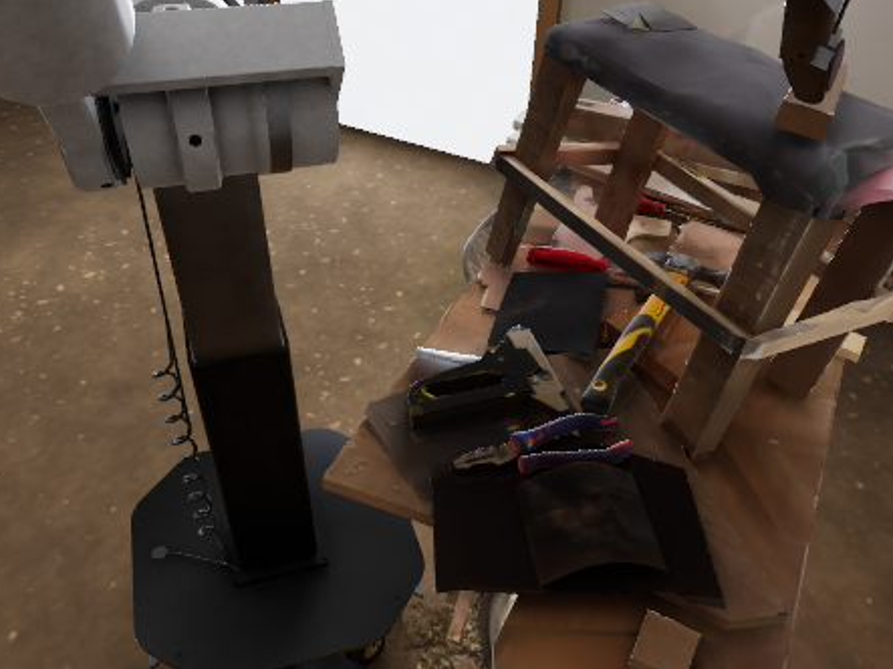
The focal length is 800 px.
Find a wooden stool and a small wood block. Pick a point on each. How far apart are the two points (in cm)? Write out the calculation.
Wooden stool: pixel (865, 142), depth ~ 65.2 cm
Small wood block: pixel (650, 661), depth ~ 62.3 cm
Offset across the image ~ 45.3 cm
Depth offset = 65.2 - 62.3 = 2.9 cm
Distance = sqrt(offset across the image**2 + depth offset**2) = sqrt(45.3**2 + 2.9**2) = 45.4 cm
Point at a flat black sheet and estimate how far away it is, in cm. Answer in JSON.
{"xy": [472, 514], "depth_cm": 71.7}
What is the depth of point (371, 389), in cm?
218.6
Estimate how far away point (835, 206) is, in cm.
63.2
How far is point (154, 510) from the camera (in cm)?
156.0
